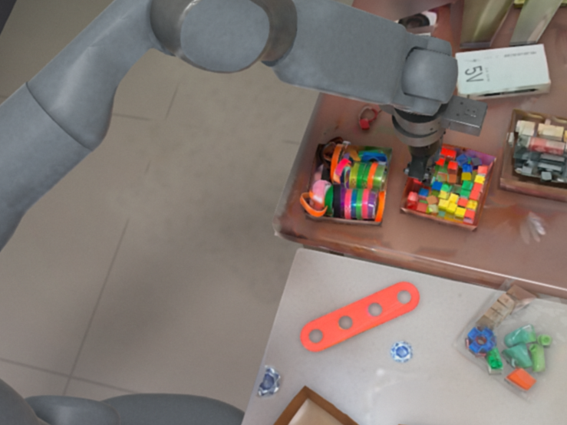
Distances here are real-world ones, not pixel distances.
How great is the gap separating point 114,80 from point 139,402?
1130 millimetres

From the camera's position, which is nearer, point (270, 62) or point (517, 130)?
point (270, 62)

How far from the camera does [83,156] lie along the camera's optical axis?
2.428 ft

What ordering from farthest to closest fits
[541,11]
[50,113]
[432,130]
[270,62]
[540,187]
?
[541,11]
[540,187]
[432,130]
[270,62]
[50,113]

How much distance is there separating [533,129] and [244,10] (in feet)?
2.219

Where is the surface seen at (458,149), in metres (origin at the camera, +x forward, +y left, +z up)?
(1.256, -0.291, 0.104)

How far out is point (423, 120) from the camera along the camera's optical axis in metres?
1.004

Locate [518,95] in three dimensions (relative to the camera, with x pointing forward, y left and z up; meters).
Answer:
(1.314, -0.408, 0.203)

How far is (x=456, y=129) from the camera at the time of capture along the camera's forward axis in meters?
1.018

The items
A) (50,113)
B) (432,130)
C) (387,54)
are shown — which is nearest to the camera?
(50,113)

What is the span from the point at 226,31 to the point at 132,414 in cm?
119.0

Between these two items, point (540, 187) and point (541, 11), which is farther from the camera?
point (541, 11)

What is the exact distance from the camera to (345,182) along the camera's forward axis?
4.229 feet

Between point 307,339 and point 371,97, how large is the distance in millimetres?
467

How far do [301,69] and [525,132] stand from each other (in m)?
0.547

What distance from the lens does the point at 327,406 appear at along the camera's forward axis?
1.138 metres

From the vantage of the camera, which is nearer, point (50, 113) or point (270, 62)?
point (50, 113)

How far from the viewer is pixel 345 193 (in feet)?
4.062

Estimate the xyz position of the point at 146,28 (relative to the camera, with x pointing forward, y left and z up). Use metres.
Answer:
(0.719, 0.128, 0.171)

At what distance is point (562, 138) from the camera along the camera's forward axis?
1.213 metres

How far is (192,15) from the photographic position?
2.229 ft

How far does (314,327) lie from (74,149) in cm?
59.6

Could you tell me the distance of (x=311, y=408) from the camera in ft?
3.795
